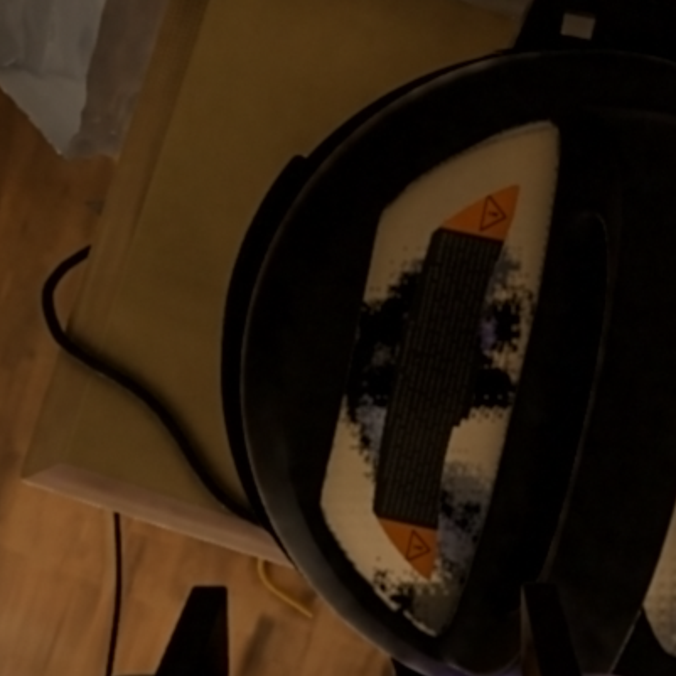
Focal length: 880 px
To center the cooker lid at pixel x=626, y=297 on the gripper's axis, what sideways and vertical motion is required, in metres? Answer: 0.07 meters to the right / 0.05 meters up
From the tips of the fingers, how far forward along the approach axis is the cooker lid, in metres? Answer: 0.08 meters
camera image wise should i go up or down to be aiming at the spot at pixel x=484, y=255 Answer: Up
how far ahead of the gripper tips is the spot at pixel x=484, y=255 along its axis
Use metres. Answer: 0.12 meters
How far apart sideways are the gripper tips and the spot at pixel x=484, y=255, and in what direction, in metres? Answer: 0.03 meters to the right
